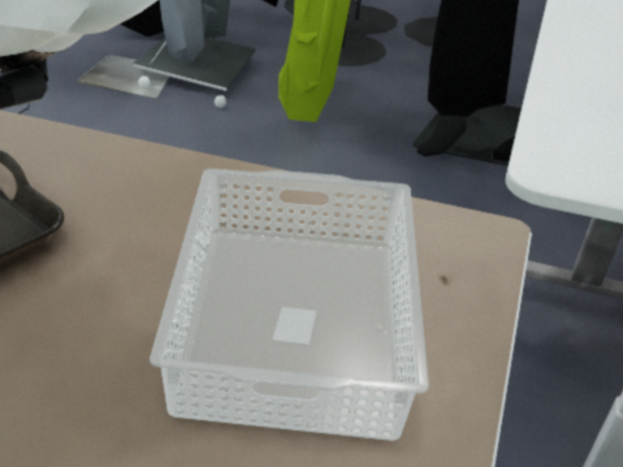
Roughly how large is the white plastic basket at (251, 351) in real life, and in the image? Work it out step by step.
Actual size ≈ 21.2 cm
Edge pixels: (170, 287), (422, 314)
Size in the image = sqrt((422 - 170)^2 + (314 - 287)^2) = 253 px
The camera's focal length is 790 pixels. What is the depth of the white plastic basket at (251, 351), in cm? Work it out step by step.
Distance = focal length * actual size / size in the image = 790 * 21.2 / 253 = 66.2 cm
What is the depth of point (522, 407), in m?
1.883
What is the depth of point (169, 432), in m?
0.649
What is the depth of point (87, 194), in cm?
92.1
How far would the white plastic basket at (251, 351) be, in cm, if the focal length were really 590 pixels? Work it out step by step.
Distance = focal length * actual size / size in the image = 590 * 21.2 / 253 = 49.4 cm
